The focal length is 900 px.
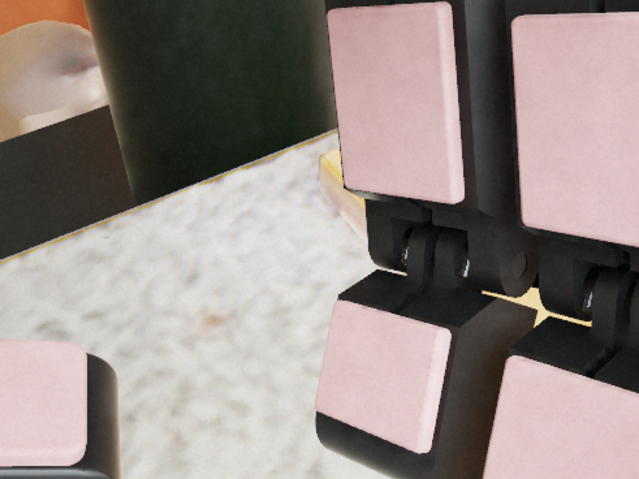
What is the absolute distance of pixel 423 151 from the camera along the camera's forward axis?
132 millimetres

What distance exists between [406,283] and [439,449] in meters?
0.029

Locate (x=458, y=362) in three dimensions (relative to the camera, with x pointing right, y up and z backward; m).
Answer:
(0.021, -0.018, -0.135)

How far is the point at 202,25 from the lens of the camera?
513 millimetres

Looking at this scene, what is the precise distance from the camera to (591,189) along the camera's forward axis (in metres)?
0.116

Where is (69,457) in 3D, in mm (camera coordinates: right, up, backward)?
(-36, -31, -130)

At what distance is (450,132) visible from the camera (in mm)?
128

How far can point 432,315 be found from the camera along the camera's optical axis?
13.9 cm

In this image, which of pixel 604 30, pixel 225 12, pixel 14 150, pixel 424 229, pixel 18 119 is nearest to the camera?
pixel 604 30

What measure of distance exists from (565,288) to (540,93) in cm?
3.1

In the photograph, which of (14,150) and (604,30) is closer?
(604,30)

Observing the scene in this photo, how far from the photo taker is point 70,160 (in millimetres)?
940

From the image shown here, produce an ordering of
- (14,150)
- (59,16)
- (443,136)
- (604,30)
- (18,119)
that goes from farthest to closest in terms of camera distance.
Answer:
(59,16) → (18,119) → (14,150) → (443,136) → (604,30)

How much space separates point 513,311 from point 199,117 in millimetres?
438

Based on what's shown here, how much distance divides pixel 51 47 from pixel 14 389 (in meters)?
1.403

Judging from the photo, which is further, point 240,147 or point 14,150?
point 14,150

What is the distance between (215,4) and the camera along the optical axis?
505 mm

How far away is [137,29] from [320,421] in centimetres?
41.7

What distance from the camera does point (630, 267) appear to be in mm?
123

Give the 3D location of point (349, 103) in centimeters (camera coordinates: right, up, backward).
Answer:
(0.5, 2.2, -14.1)

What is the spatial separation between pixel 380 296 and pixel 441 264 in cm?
1.1

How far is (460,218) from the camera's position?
0.460 feet
